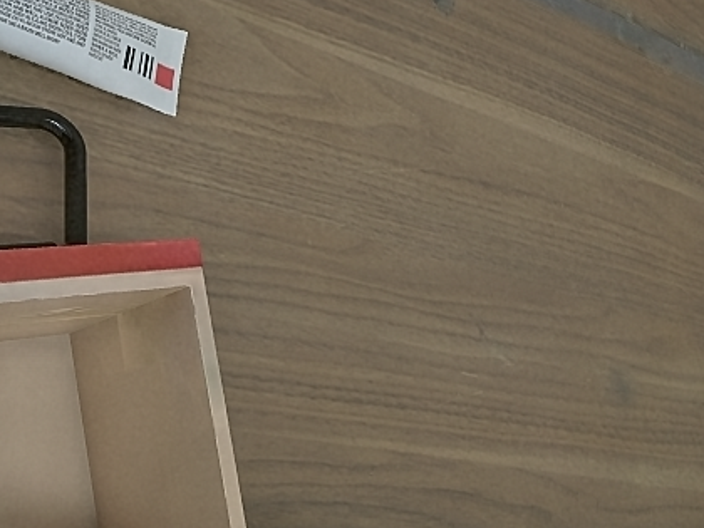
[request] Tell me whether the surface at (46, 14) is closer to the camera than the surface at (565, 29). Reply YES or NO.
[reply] YES
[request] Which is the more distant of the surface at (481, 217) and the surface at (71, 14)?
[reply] The surface at (481, 217)
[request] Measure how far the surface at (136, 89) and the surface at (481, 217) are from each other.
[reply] Around 20.1 cm
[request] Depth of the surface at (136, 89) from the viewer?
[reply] Around 45.3 cm
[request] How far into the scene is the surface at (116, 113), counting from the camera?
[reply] Around 45.7 cm
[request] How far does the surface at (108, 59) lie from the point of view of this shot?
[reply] Around 44.1 cm
